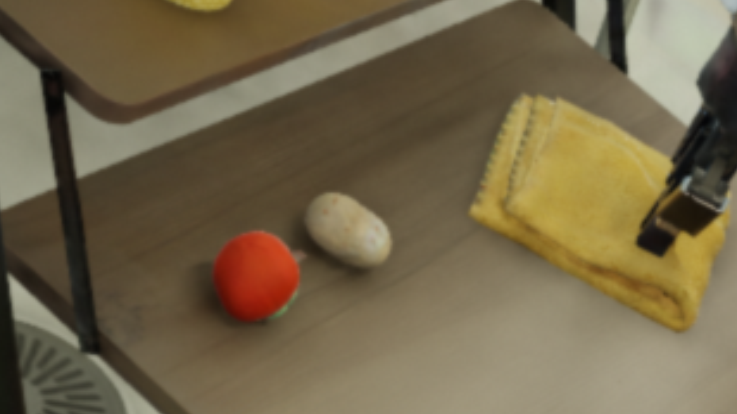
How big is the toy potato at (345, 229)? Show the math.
Real span ≈ 5.7 cm
Edges: (310, 204), (384, 257)
Span in pixels = √((384 − 310)² + (257 − 204)²) = 91 px
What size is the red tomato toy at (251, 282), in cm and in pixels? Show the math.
Real span ≈ 5.3 cm
Edges: (232, 316), (277, 239)
Span in pixels = √((277 − 232)² + (316 − 239)²) = 89 px
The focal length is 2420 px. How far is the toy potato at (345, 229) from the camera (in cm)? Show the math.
Depth = focal length × real span ÷ span in pixels = 2420 × 5.7 ÷ 91 = 151.6 cm
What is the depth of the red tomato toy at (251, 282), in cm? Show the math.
Depth = focal length × real span ÷ span in pixels = 2420 × 5.3 ÷ 89 = 144.1 cm
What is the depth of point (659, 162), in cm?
177.8
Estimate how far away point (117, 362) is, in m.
1.385
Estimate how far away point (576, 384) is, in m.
1.563
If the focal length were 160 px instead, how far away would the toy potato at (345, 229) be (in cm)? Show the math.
Depth = focal length × real span ÷ span in pixels = 160 × 5.7 ÷ 91 = 10.0 cm
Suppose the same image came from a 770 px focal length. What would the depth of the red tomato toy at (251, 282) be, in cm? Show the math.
Depth = focal length × real span ÷ span in pixels = 770 × 5.3 ÷ 89 = 45.9 cm
